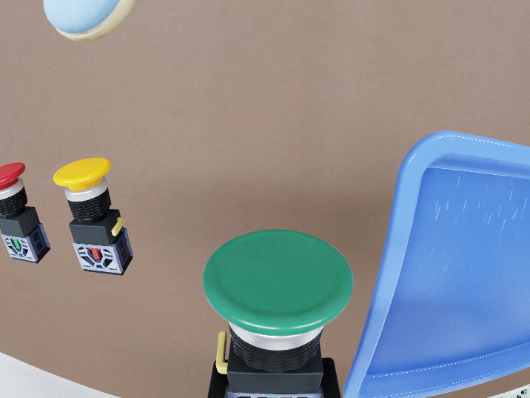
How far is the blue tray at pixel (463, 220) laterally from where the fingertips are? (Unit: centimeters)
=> Right: 14.2 centimeters
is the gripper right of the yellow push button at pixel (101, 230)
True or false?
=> True
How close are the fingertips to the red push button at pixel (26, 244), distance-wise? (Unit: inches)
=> About 8.2 inches
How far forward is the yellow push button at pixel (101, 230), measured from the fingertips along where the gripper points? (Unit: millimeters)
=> About 73 millimeters
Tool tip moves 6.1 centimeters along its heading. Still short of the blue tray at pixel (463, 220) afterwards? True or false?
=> True
